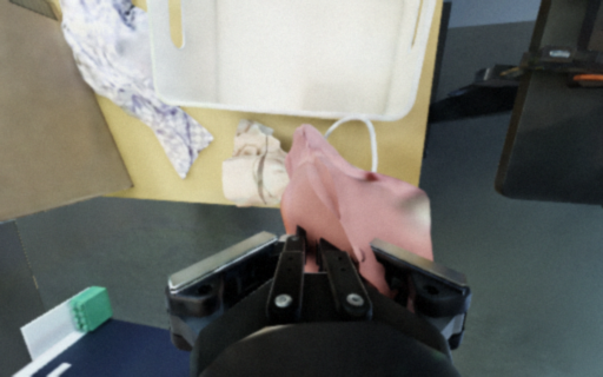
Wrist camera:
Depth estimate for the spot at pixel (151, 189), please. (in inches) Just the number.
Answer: 22.9
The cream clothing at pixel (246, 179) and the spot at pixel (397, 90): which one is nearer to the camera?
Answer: spot at pixel (397, 90)
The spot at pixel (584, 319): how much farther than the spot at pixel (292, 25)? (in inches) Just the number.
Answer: 30.5
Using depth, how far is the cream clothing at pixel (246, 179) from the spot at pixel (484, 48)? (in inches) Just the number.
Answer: 50.6
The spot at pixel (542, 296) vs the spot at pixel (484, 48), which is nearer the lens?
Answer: spot at pixel (484, 48)
